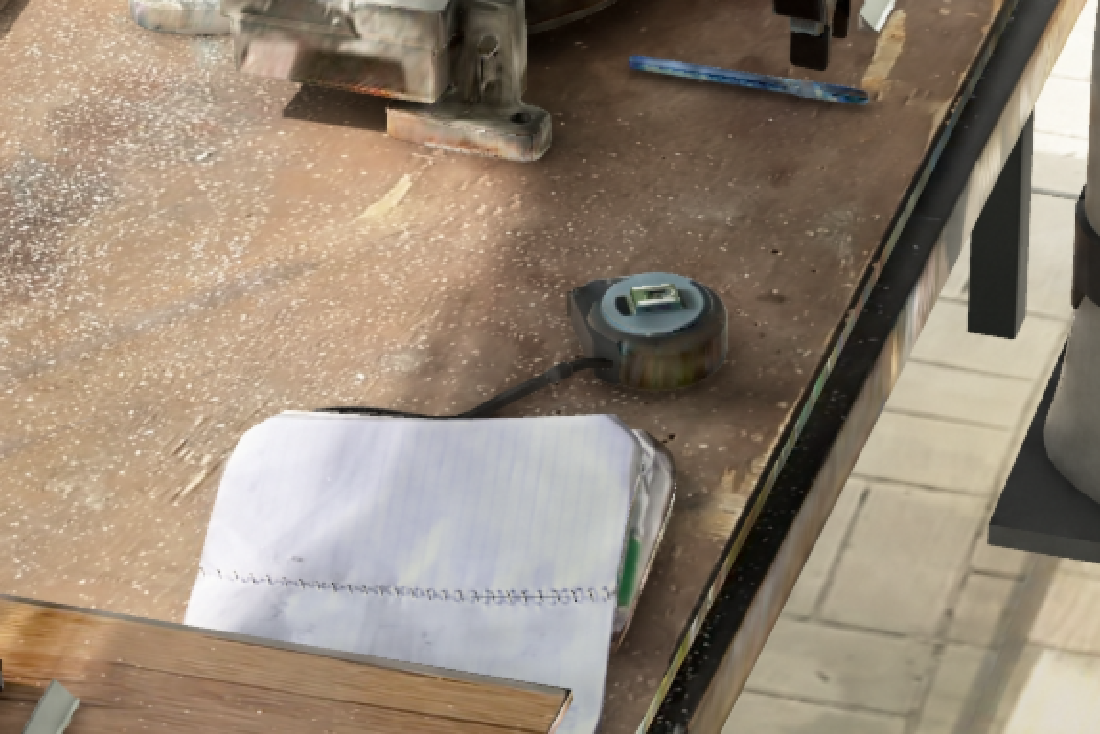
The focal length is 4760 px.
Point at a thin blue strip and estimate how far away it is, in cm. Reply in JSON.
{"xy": [750, 79], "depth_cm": 263.8}
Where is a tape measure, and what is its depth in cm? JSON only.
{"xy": [660, 338], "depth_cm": 237.4}
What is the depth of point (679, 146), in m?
2.592
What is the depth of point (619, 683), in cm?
218.5
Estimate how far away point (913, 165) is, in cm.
257.2
